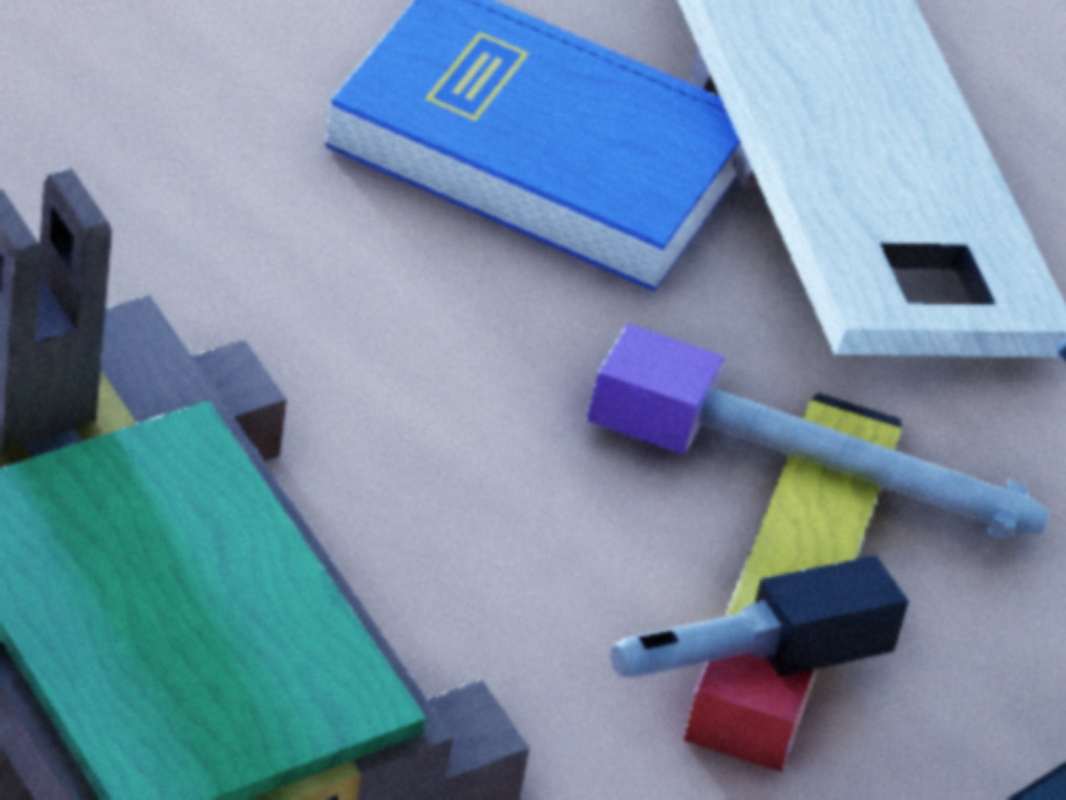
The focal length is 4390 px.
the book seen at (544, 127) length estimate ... 0.107 m
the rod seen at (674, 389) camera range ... 1.161 m
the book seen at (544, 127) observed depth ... 1.229 m
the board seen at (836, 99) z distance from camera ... 1.245 m
